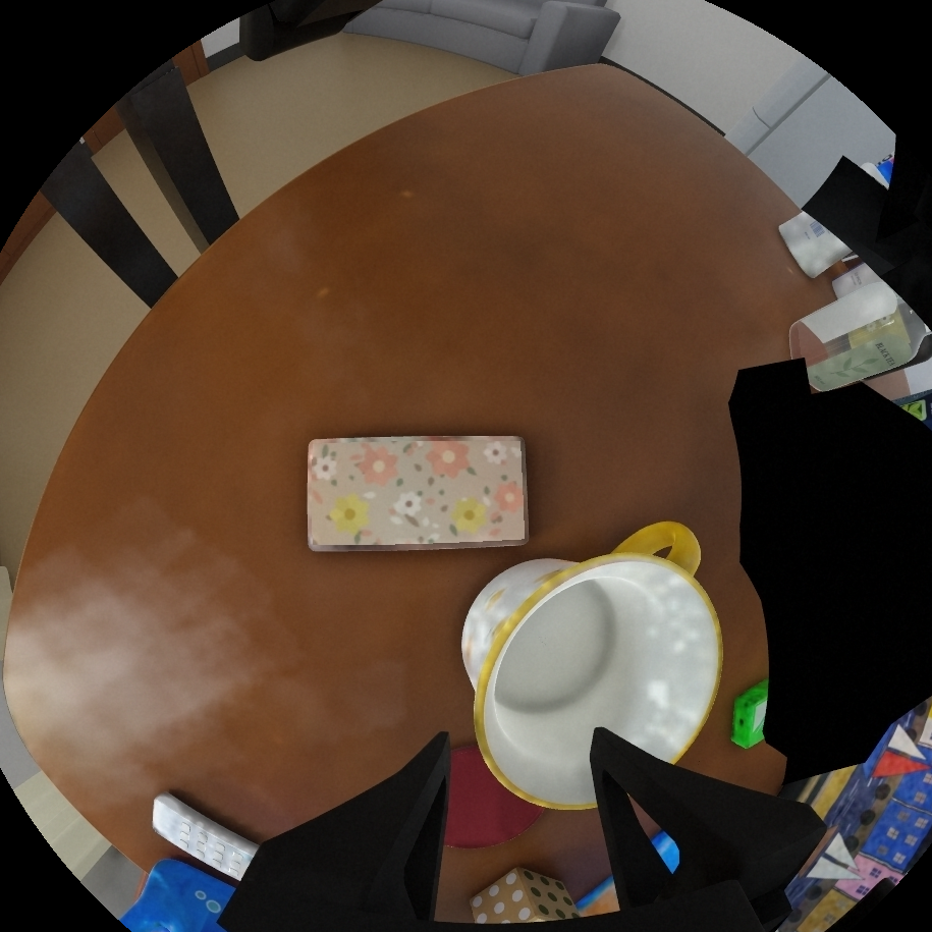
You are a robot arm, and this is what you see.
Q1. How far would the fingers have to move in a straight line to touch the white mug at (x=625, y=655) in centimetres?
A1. My estimate: 10.3 cm.

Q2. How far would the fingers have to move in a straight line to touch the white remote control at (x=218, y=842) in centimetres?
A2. My estimate: 24.0 cm.

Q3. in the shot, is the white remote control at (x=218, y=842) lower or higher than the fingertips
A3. In the shot, the white remote control at (x=218, y=842) appears lower than the fingertips.

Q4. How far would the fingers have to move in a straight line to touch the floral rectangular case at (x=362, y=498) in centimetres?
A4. My estimate: 12.4 cm.

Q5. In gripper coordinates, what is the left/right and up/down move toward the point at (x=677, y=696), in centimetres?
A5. Aligning the claw with the point at (x=677, y=696) in the end effector's frame takes 7.1 cm right and 1.0 cm down.

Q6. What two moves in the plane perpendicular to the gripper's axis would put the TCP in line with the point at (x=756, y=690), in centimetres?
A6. The sideways and vertical offset from the gripper's axis to the point at (x=756, y=690) is 20.2 cm right and 8.3 cm down.

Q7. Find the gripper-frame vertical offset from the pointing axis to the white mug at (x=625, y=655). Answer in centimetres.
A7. Move the gripper 1.3 cm down.

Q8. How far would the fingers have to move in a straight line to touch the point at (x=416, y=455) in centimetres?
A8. My estimate: 13.1 cm.

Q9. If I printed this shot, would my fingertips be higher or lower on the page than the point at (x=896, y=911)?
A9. In the shot, the fingertips appear higher than the point at (x=896, y=911).

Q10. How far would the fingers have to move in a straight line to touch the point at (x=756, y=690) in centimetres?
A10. My estimate: 24.7 cm.

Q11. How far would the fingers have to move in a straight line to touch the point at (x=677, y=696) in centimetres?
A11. My estimate: 7.9 cm.

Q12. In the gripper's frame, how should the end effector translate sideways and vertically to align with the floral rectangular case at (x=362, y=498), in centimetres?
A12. It's 6.9 cm left and 7.1 cm up in the gripper's frame.

